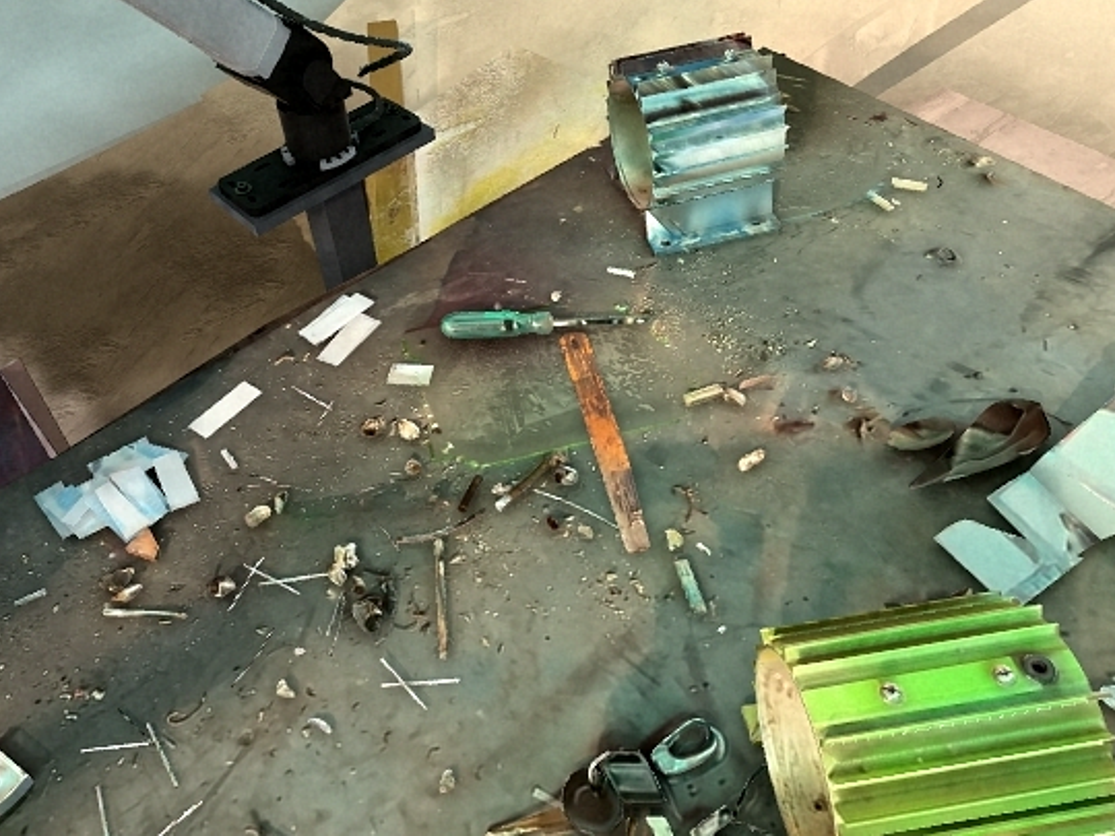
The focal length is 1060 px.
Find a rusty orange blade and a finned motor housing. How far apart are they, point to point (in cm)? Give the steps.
Rusty orange blade: pixel (603, 413), depth ≈ 76.7 cm
Finned motor housing: pixel (694, 118), depth ≈ 83.2 cm
Gap in the image plane ≈ 24.0 cm
Depth gap = 83.2 - 76.7 = 6.5 cm
Straight-line distance = √(gap in the image plane² + depth gap²) = √(24.0² + 6.5²) = 24.9 cm
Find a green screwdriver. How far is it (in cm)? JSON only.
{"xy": [544, 325], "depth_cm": 82.0}
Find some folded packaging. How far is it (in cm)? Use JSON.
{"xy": [1101, 496], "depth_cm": 65.8}
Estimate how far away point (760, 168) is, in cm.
86.0
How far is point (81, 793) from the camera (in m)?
0.600
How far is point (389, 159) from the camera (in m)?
1.029
